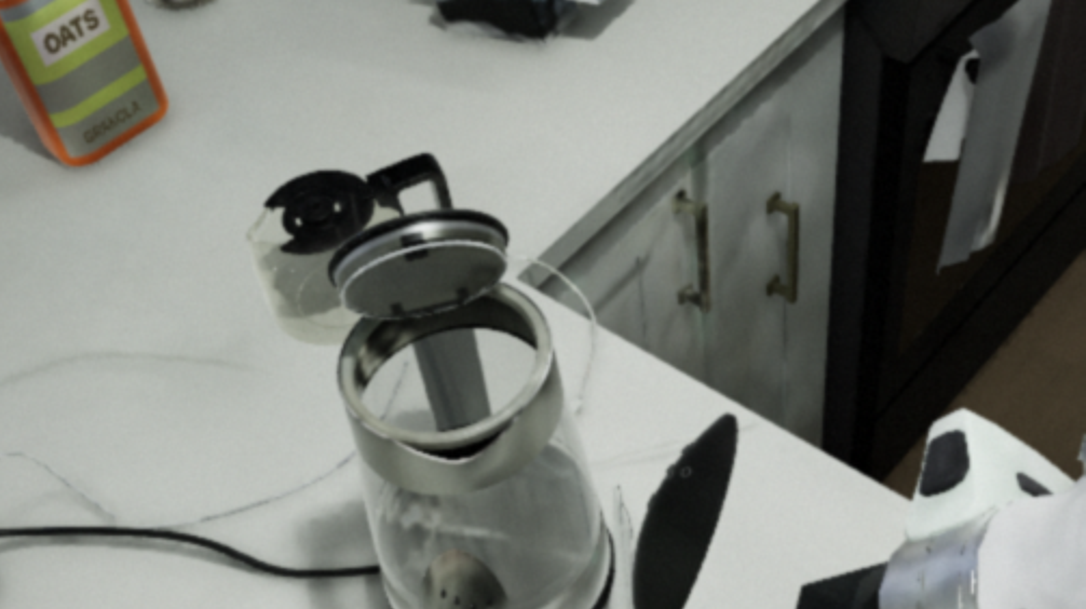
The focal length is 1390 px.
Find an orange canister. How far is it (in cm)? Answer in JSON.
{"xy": [65, 59], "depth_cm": 125.7}
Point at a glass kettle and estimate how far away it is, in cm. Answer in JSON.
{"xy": [473, 471], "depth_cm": 74.3}
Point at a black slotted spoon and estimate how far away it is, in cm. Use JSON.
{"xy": [681, 506], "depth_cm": 64.6}
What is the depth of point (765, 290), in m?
1.550
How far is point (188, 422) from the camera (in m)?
1.105
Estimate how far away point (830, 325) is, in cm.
174.6
